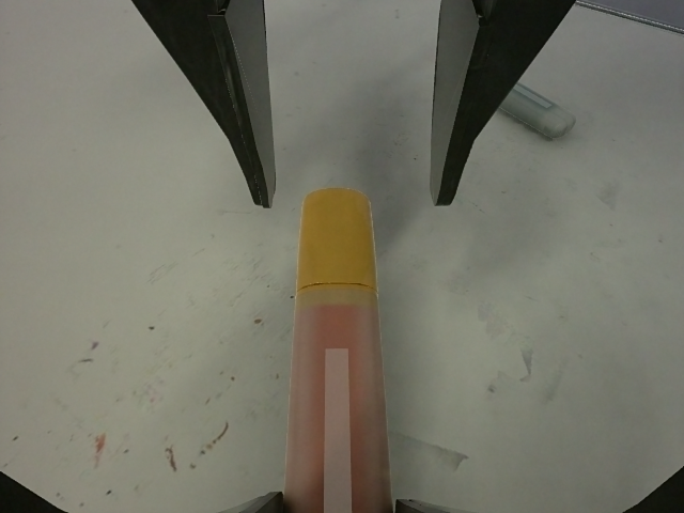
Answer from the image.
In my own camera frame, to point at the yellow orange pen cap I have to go up.
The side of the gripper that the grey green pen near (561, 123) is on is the right.
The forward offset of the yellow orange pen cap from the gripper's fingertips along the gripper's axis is seven centimetres.
